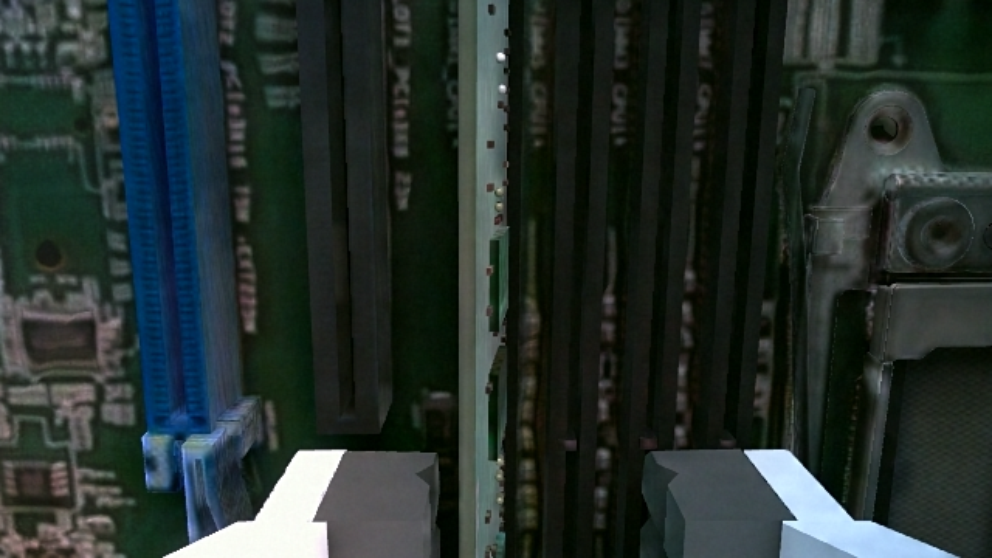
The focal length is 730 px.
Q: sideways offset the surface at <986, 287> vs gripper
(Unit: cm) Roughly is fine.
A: Right 5 cm.
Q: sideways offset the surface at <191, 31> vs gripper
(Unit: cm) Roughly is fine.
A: Left 4 cm.
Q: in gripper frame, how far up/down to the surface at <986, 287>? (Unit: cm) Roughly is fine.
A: Up 2 cm.
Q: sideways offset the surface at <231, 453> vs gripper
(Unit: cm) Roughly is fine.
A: Left 4 cm.
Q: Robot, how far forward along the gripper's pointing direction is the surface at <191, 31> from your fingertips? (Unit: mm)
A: Approximately 10 mm.
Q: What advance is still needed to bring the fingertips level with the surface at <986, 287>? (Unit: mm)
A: Approximately 10 mm.
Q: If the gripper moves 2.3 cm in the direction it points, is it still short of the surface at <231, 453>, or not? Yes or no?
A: No.
